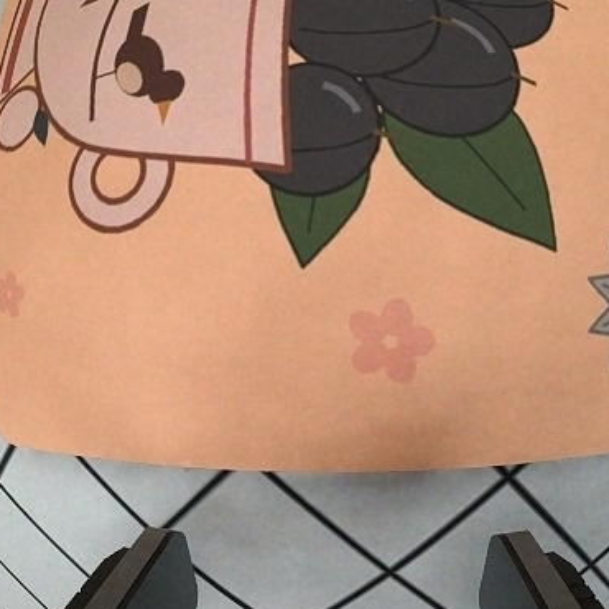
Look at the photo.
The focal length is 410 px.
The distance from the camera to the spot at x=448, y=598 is 8.5 cm.
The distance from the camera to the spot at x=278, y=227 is 8.0 cm.
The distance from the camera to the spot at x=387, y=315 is 7.9 cm.
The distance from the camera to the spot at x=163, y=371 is 8.5 cm.
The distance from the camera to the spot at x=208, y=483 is 8.9 cm.
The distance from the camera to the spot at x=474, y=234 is 7.6 cm.
